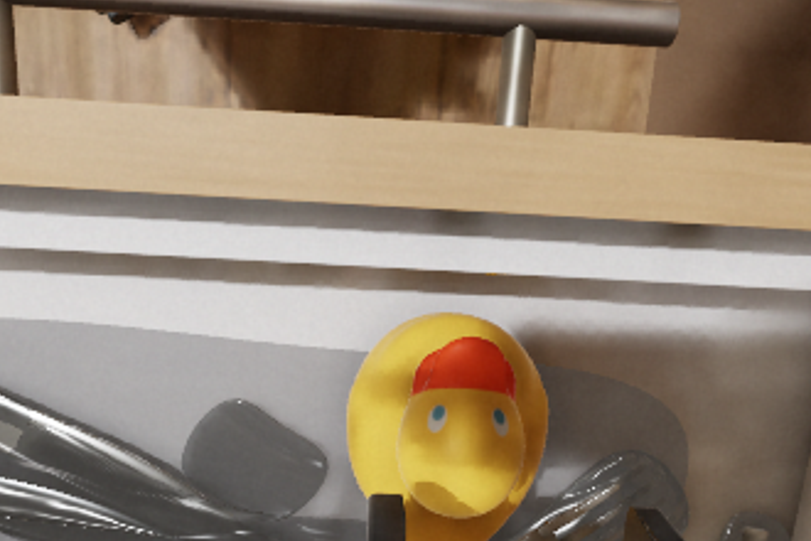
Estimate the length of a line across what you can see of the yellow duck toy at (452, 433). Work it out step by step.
True size ≈ 6.6 cm
Endpoints: (370, 351), (520, 502)
Size in pixels = √((520 - 370)² + (502 - 351)²) = 213 px
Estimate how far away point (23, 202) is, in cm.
18.2
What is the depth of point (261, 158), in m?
0.152
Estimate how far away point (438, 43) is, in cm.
89.4
